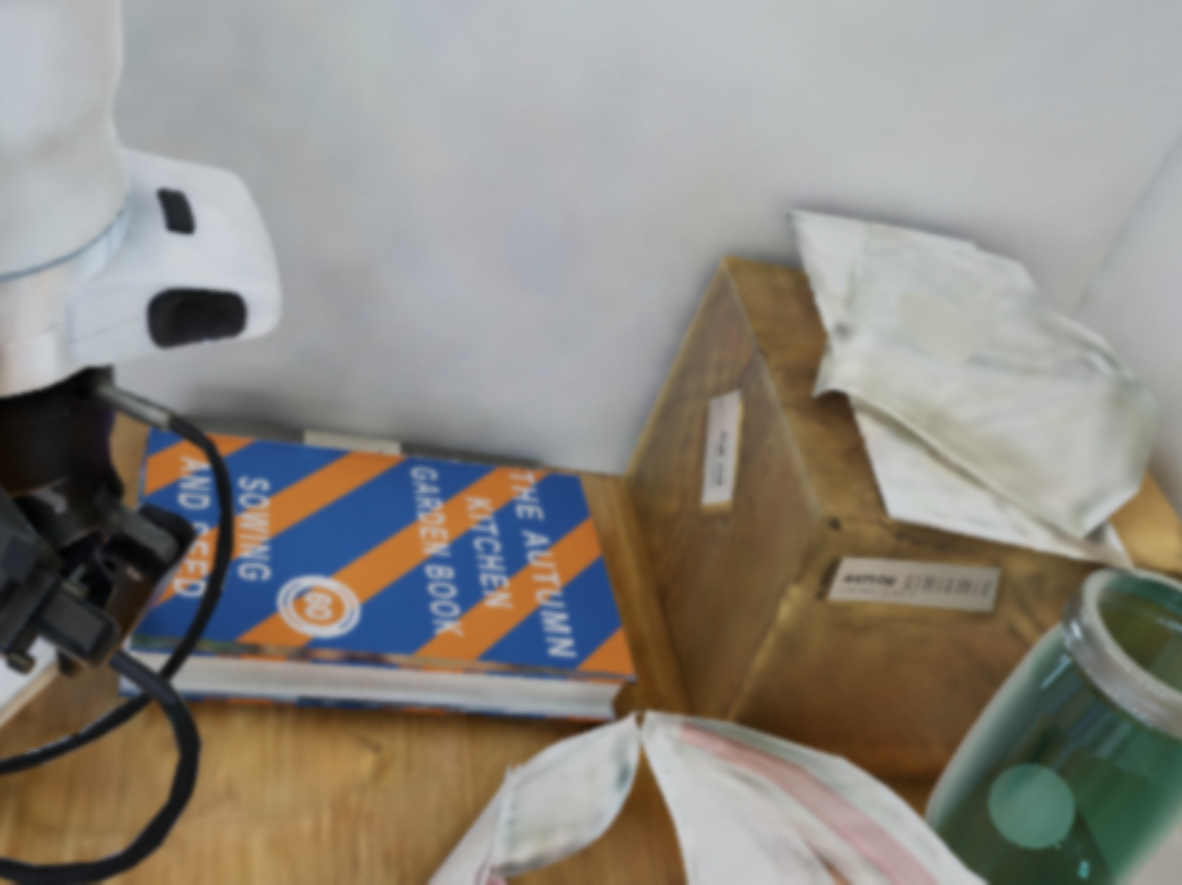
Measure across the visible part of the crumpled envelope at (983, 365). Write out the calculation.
Real span ≈ 16.0 cm
Edges: (852, 295), (1149, 455)
Apparent span = √((1149 - 852)² + (455 - 295)²) = 337 px
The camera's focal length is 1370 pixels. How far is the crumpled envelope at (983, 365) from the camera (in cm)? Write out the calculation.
Depth = focal length · real span / apparent span = 1370 · 16.0 / 337 = 65.0 cm
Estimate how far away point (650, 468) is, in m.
0.793
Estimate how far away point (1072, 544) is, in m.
0.607
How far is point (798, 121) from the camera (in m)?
0.708
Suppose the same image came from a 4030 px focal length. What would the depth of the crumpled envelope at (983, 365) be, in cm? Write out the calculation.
Depth = focal length · real span / apparent span = 4030 · 16.0 / 337 = 191.3 cm
